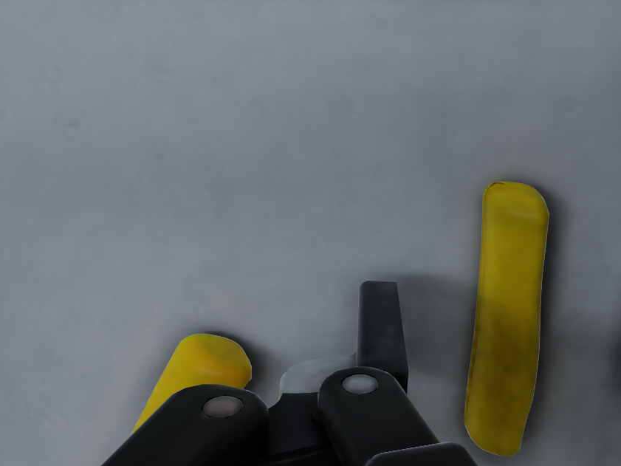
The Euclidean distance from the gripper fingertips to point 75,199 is 86 millimeters.
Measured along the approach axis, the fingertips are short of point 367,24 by 8 millimeters.
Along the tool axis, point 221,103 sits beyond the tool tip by 8 millimeters.
